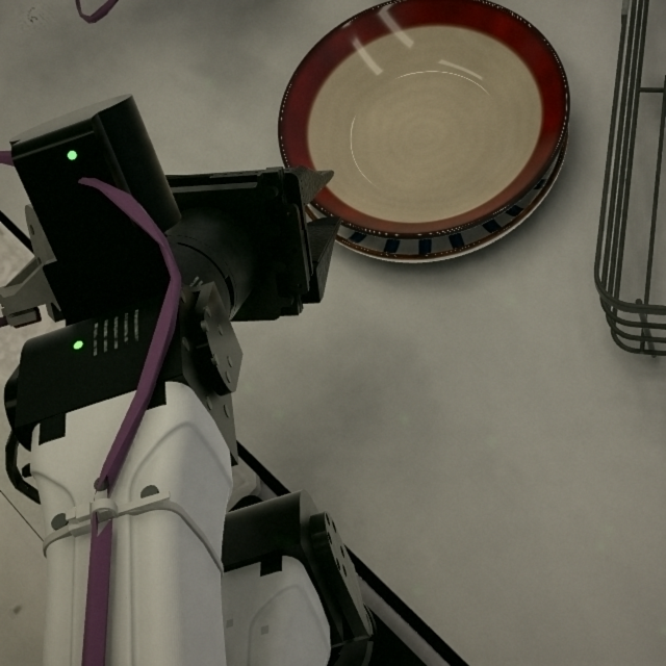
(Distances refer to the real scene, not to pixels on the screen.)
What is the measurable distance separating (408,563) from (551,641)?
0.314 ft

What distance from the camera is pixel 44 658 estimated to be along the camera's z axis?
33.0 cm

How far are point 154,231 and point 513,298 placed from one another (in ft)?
1.172

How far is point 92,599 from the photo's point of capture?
326 millimetres

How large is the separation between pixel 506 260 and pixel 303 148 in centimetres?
16.4

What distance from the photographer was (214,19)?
0.895 m

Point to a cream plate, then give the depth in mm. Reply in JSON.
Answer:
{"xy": [412, 146], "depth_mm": 777}

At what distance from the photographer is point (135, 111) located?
1.540 feet

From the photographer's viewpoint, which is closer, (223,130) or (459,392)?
(459,392)

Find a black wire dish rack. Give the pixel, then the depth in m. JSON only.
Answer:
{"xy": [635, 308], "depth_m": 0.581}

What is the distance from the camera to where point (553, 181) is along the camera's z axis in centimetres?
73.3

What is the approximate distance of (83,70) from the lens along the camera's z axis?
2.966ft

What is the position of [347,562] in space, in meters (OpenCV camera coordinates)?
(0.007, 0.117, 0.556)

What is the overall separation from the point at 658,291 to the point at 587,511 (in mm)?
154

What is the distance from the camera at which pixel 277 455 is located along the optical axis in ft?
2.351

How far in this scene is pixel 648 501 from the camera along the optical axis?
64.9 cm

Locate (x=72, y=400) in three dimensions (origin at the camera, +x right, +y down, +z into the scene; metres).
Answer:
(-0.095, 0.024, 0.396)

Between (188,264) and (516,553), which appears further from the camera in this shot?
(516,553)

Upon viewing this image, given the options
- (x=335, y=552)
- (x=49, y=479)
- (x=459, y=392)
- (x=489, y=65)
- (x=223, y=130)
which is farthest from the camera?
(x=223, y=130)
